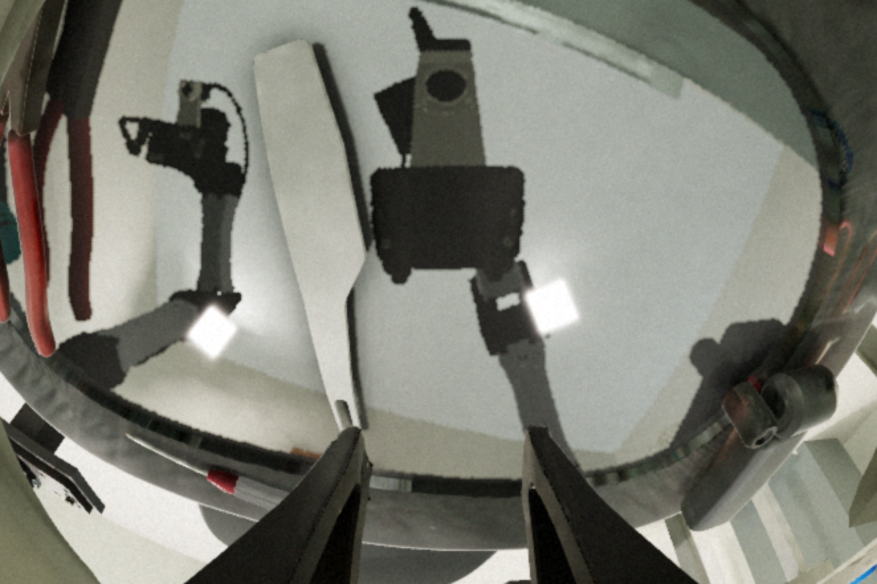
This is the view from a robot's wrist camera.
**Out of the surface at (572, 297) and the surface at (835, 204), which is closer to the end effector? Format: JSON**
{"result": "surface at (572, 297)"}

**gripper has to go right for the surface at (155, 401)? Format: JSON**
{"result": false}

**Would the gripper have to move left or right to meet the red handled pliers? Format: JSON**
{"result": "left"}

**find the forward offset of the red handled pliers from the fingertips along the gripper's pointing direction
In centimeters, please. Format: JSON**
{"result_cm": 3}

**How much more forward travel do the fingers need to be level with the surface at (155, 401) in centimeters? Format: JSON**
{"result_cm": 5}

